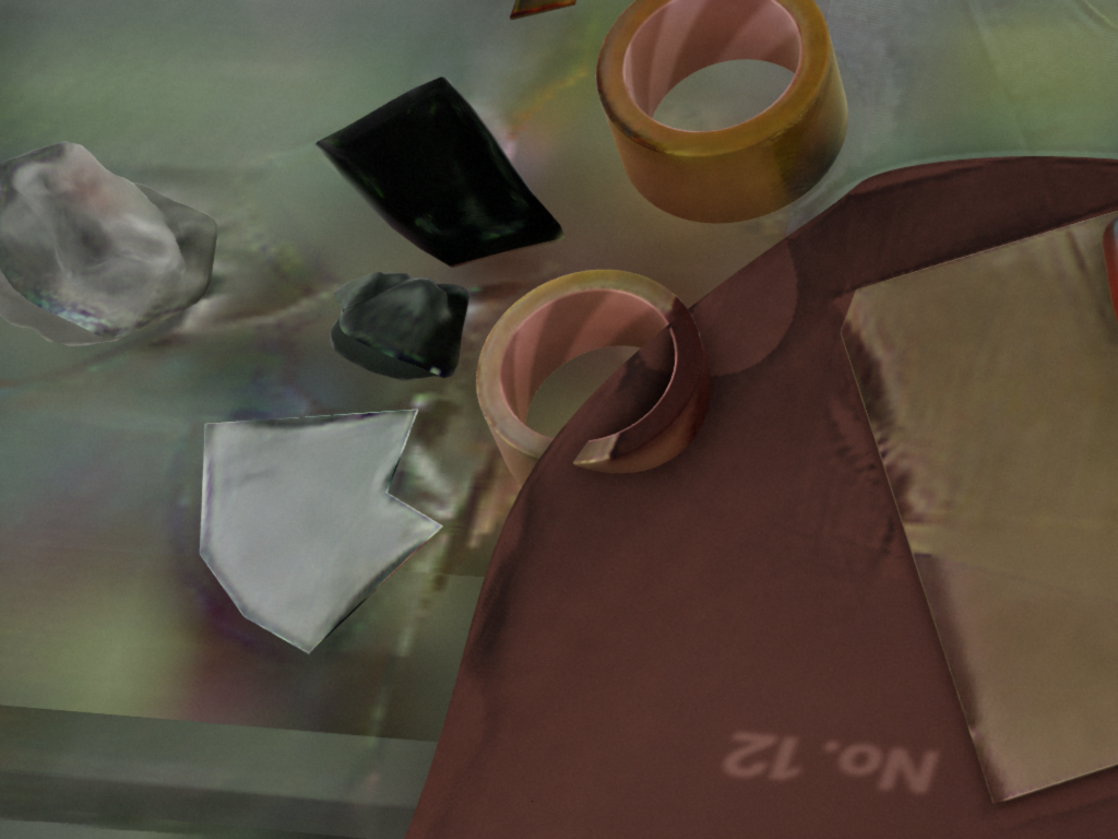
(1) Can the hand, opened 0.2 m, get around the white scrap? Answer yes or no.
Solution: Yes.
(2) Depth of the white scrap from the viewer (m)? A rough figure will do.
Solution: 1.5 m.
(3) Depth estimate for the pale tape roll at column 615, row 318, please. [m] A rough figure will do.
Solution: 1.5 m.
